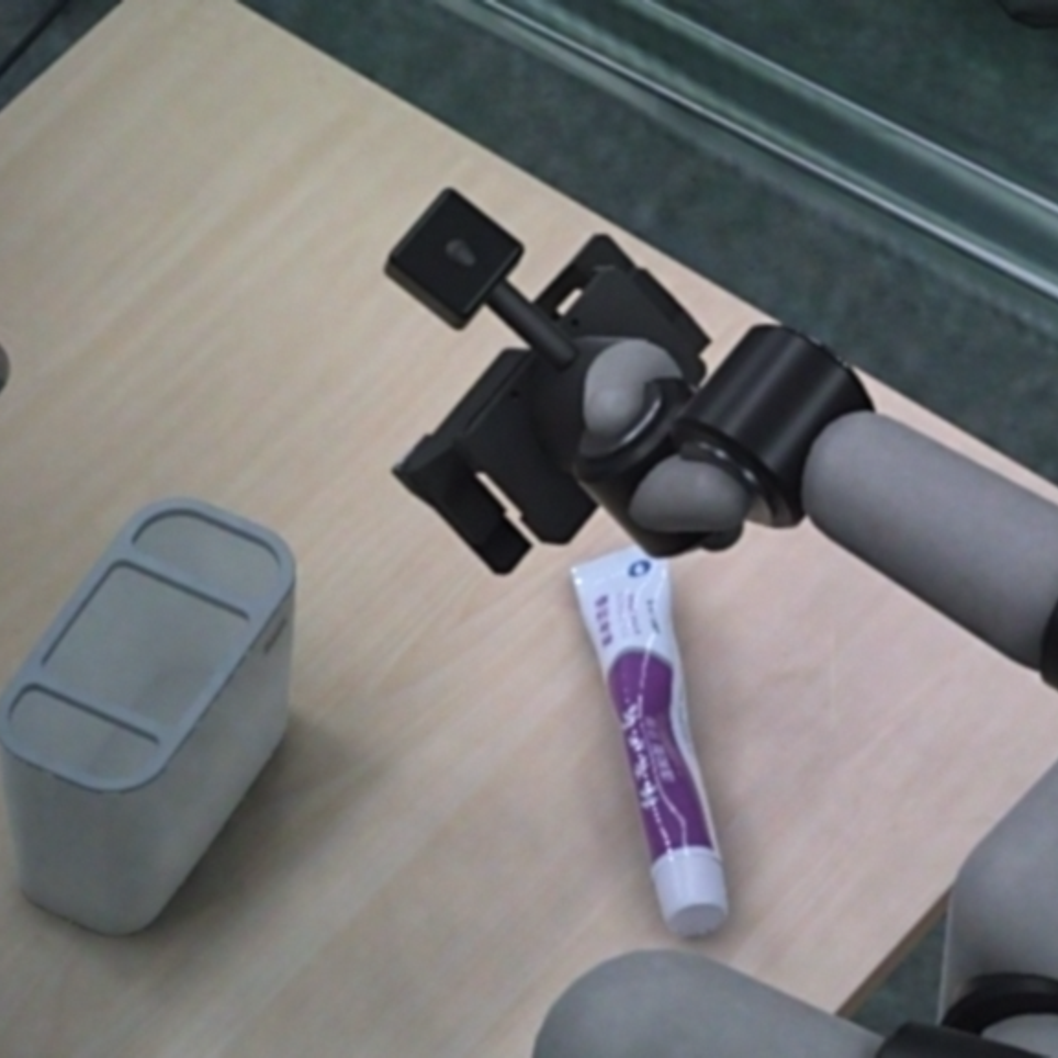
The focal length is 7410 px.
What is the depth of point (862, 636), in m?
3.24
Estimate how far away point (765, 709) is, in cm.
321.7
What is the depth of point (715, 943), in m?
3.14
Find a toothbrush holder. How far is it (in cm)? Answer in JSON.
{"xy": [133, 757], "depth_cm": 318.5}
